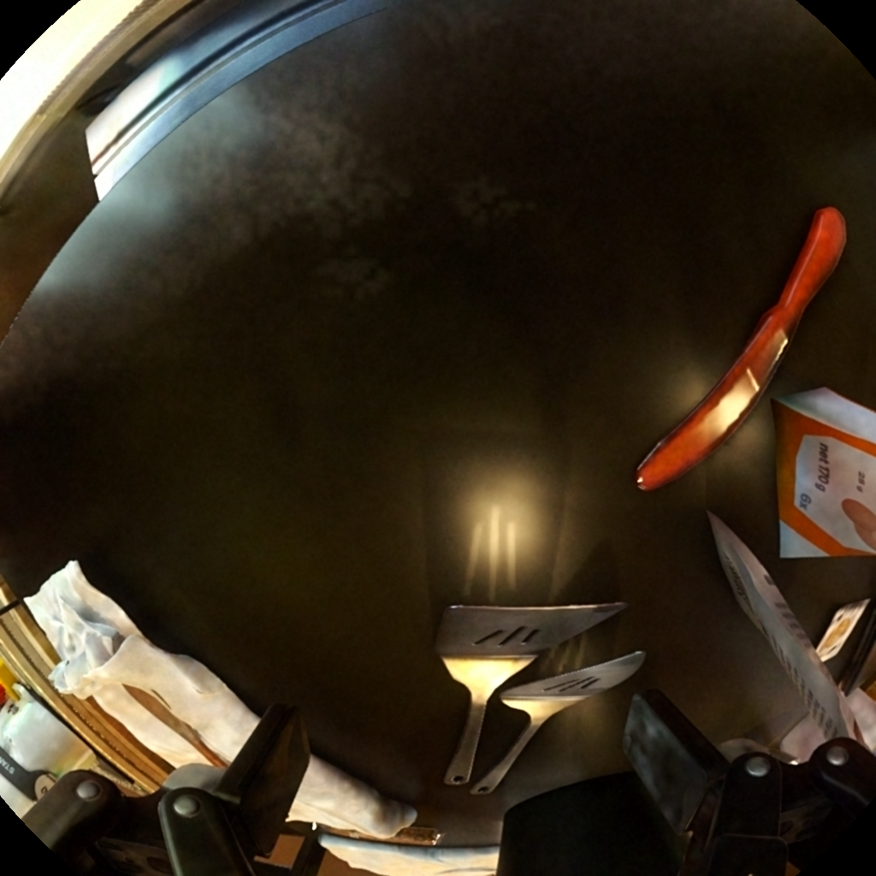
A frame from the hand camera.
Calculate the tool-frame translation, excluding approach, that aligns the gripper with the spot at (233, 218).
In the gripper's own frame, pointing the fingers straight at the spot at (233, 218) calls for a shift of 8.3 cm left and 15.6 cm up.

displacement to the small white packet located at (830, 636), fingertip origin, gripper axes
34.1 cm right, 9.6 cm down and 10.1 cm forward, relative to the hand.

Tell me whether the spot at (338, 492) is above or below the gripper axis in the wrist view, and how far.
Nudge it 5.7 cm up.

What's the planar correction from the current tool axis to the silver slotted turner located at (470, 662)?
Aligning the claw with the silver slotted turner located at (470, 662) in the tool frame takes 0.8 cm right and 3.3 cm down.

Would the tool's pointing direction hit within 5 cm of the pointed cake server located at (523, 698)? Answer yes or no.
no

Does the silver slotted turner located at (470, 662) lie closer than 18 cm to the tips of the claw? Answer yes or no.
yes

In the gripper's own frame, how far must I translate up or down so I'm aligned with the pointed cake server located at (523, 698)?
The up/down move of the end effector in its own frame that lines it up with the pointed cake server located at (523, 698) is 7.0 cm down.

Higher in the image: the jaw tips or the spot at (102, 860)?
In the image, the jaw tips appear higher than the spot at (102, 860).

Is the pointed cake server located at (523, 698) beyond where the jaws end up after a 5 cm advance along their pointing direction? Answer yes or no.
yes

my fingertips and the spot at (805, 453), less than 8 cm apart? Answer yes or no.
no

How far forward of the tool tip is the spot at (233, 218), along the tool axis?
About 1.5 cm, forward only.

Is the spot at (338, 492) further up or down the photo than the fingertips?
In the photo, the spot at (338, 492) appears further up.

